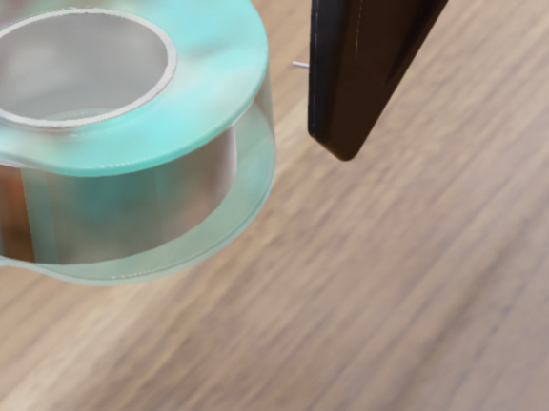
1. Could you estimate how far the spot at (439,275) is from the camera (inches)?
Roughly 19.5 inches from the viewpoint.
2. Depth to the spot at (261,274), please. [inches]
It's about 19.7 inches away.
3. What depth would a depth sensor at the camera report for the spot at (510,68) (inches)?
Its depth is about 21.8 inches.
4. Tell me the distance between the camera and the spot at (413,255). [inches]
Looks like 19.7 inches.
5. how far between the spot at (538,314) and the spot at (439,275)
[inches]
Just about 0.9 inches.
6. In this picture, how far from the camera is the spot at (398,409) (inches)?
18.2 inches.
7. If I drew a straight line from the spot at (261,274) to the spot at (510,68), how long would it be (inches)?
I get 3.5 inches.
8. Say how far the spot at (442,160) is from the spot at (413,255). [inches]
Close to 1.3 inches.
